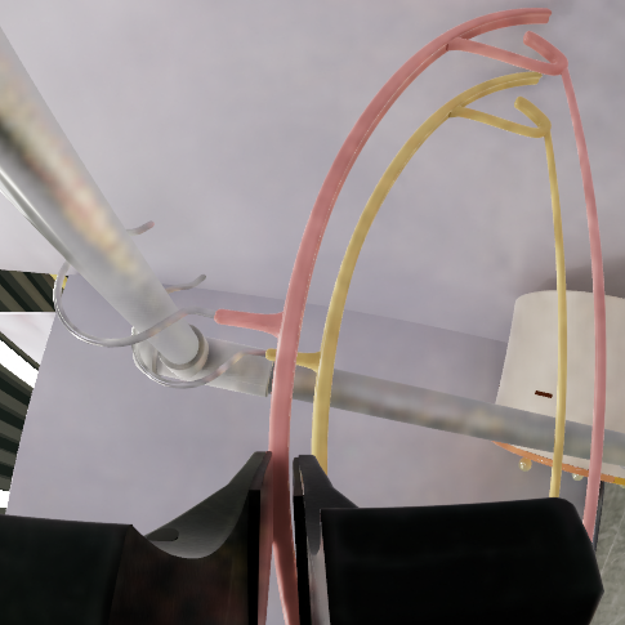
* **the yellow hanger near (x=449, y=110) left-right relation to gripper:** Right.
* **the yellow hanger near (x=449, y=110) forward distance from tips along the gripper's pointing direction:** 177 millimeters.
